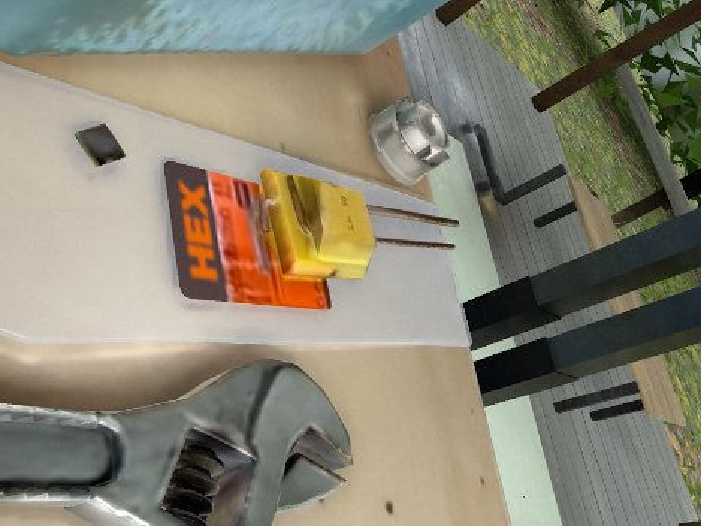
### From the camera, how far is the grey finned cylinder at pixel 414,151? Give it in cm.
36.3

### The yellow block at pixel 332,247 vs the silver adjustable wrench at pixel 123,471: how much deeper into the scene is the first? Give it in cm.
10.7

### Work out how far the spot at pixel 138,453 is from the camera's viewpoint. Give it in cm.
16.4

### What is the depth value of the spot at pixel 221,458? Give it in cm.
19.0

### What's the z-distance of the spot at pixel 51,30 from the camera? Give it in cm.
19.1

### The spot at pixel 628,317 is how far from the camera? Give it in cm.
77.7

### In three-dimensional space, how far apart are the spot at pixel 221,458 and the grey finned cylinder at pixel 414,151? Give it in cm.
22.9

### How far away does the spot at pixel 568,342 sit from the point where this was shot? Give it in cm.
82.1

